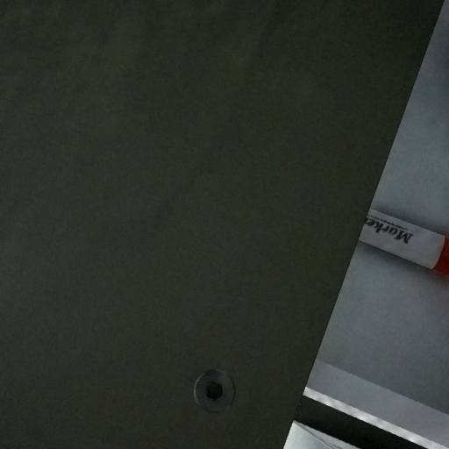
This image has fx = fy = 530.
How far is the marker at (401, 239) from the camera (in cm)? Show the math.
Real size ≈ 2.0 cm
Edge pixels: (396, 255), (408, 222)
Size in pixels = √((408 − 396)² + (255 − 222)²) = 35 px
Depth = focal length × real size / size in pixels = 530 × 2.0 / 35 = 30.3 cm
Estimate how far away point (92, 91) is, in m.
0.136
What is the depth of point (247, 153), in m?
0.131
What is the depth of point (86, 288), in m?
0.122
